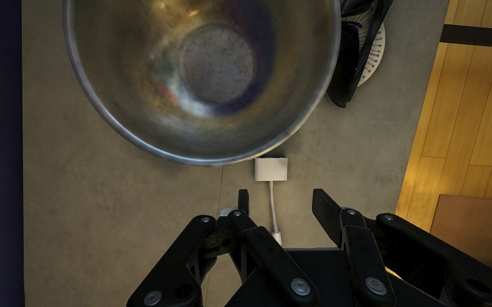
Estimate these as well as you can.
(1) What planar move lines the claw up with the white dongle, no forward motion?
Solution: 0.2 cm left, then 1.0 cm up.
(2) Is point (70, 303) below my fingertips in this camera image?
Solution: Yes.
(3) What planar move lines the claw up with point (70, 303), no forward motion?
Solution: 24.9 cm left, then 16.6 cm down.
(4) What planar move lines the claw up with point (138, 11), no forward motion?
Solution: 12.5 cm left, then 15.9 cm up.
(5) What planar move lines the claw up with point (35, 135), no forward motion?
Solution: 26.0 cm left, then 4.4 cm up.
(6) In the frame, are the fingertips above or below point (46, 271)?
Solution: Above.
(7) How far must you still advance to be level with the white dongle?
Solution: 5.9 cm.
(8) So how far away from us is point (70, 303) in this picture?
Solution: 24.6 cm.
